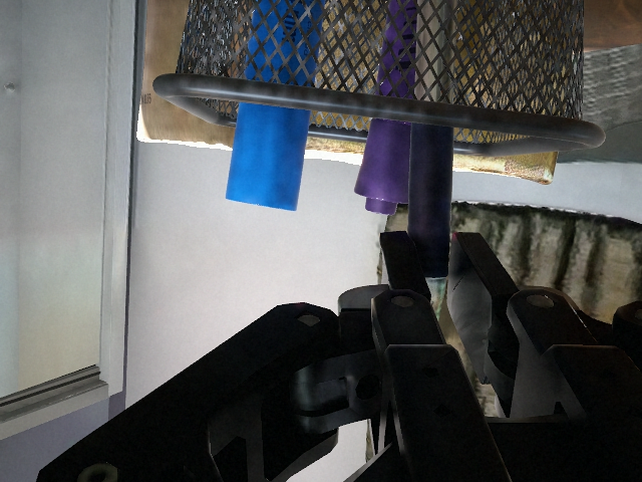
Going straight from the mesh pen holder located at (534, 126) to point (239, 152) covers seventy-two millimetres.
Going straight from point (469, 477) to the blue marker located at (279, 132) covers one hundred six millimetres.
Going straight from point (611, 8) to point (496, 123) covers three hundred thirty-one millimetres.
Going straight from point (498, 459) to point (416, 332) covers thirty-six millimetres.
The distance between the camera and the mesh pen holder located at (534, 126) comes out to one hundred thirty millimetres.
